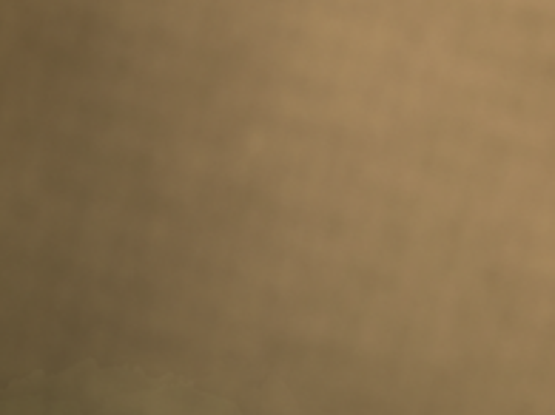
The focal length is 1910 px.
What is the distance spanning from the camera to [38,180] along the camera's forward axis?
15.4 centimetres

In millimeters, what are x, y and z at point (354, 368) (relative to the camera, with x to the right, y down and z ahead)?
(6, 13, 151)

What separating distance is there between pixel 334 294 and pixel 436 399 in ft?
0.038

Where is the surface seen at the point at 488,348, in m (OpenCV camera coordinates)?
(0.016, 0.011, 0.149)

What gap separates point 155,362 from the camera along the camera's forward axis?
0.502 feet

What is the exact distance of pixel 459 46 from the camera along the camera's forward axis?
0.149 meters

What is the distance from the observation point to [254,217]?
0.497 feet

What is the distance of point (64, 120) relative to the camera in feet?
0.505

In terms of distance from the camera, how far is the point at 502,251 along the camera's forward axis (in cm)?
14.8

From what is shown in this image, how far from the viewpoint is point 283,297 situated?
0.151 meters

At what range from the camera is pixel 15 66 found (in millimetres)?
155

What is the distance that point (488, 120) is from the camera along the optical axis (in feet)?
0.487

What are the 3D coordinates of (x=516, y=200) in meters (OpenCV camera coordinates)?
(0.019, -0.001, 0.148)
